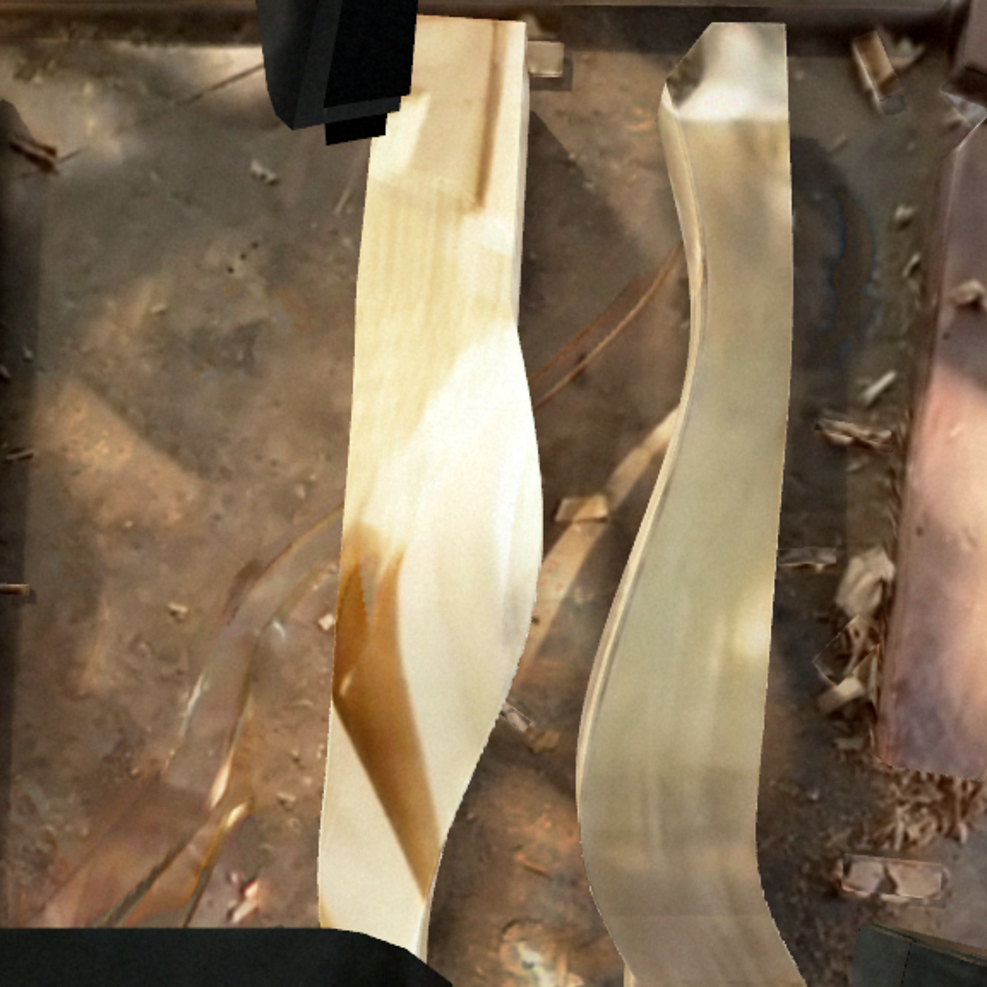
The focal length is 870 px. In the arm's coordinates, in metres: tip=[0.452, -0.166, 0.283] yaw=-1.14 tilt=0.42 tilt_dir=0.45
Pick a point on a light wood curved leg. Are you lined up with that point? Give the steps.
Light wood curved leg: pixel (674, 792)
Where the gripper would land: (561, 682)
Offset right in the image ≈ 0.033 m
Offset up in the image ≈ -0.021 m
Image right, in the arm's axes = (cos(yaw), sin(yaw)) = (cos(-1.14), sin(-1.14)) = (0.418, -0.909)
Image up, in the arm's axes = (-sin(yaw), cos(yaw)) = (0.909, 0.418)
Move = offset right · image right + offset up · image up = 0.033 · (0.418, -0.909) + (-0.021) · (0.909, 0.418) = (-0.005, -0.039) m
New position = tip + move = (0.452, -0.166) + (-0.005, -0.039) = (0.447, -0.205) m
Distance to move = √((-0.005)² + (-0.039)²) = 0.039 m
Lined up (within 0.02 m)? 0.039 ≥ 0.02, so no
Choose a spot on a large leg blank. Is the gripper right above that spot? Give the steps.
Large leg blank: pixel (432, 518)
Where the gripper would land: (561, 682)
Offset right in the image ≈ -0.040 m
Offset up in the image ≈ 0.062 m
Image right, in the arm's axes = (cos(yaw), sin(yaw)) = (cos(-1.14), sin(-1.14)) = (0.418, -0.909)
Image up, in the arm's axes = (-sin(yaw), cos(yaw)) = (0.909, 0.418)
Move = offset right · image right + offset up · image up = -0.040 · (0.418, -0.909) + 0.062 · (0.909, 0.418) = (0.040, 0.062) m
New position = tip + move = (0.452, -0.166) + (0.040, 0.062) = (0.492, -0.104) m
Distance to move = √(0.040² + 0.062²) = 0.074 m
Lined up (within 0.02 m)? 0.074 ≥ 0.02, so no
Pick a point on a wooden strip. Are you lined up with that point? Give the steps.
Wooden strip: pixel (933, 696)
Where the gripper would land: (561, 682)
Offset right in the image ≈ 0.135 m
Offset up in the image ≈ -0.001 m
Image right, in the arm's axes = (cos(yaw), sin(yaw)) = (cos(-1.14), sin(-1.14)) = (0.418, -0.909)
Image up, in the arm's axes = (-sin(yaw), cos(yaw)) = (0.909, 0.418)
Move = offset right · image right + offset up · image up = 0.135 · (0.418, -0.909) + (-0.001) · (0.909, 0.418) = (0.056, -0.123) m
New position = tip + move = (0.452, -0.166) + (0.056, -0.123) = (0.508, -0.289) m
Distance to move = √(0.056² + (-0.123)²) = 0.135 m
Lined up (within 0.02 m)? 0.135 ≥ 0.02, so no
